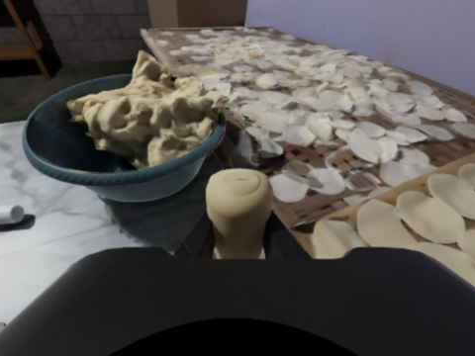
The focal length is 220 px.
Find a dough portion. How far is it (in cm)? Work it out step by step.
Location: (231, 199)
Edge pixels: (207, 213), (270, 213)
Apparent span = 270 - 207 = 63 px
Physical span ≈ 3.2 cm
Depth = focal length · physical span / apparent span = 220 · 3.2 / 63 = 11.2 cm
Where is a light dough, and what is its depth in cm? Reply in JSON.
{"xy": [130, 125], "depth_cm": 27.0}
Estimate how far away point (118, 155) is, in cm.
33.2
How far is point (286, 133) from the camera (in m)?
0.352
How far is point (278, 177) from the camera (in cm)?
28.1
